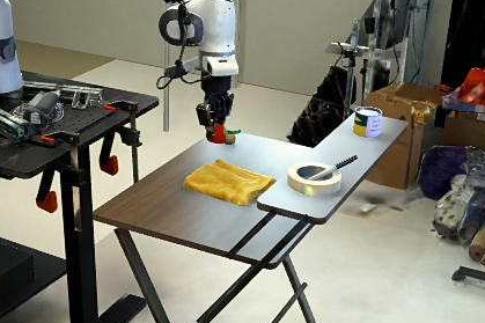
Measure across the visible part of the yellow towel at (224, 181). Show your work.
Physical size: about 16.8 cm
Opposite edges: (194, 171), (260, 193)
Apparent size = sqrt((260 - 194)^2 + (193 - 171)^2) = 70 px
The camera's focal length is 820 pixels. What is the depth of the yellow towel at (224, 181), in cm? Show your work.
Depth = focal length * physical size / apparent size = 820 * 16.8 / 70 = 196.8 cm
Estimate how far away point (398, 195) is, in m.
3.63
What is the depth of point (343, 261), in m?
3.08
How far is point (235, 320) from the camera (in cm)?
269.8
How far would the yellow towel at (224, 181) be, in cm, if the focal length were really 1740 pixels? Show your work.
Depth = focal length * physical size / apparent size = 1740 * 16.8 / 70 = 417.6 cm
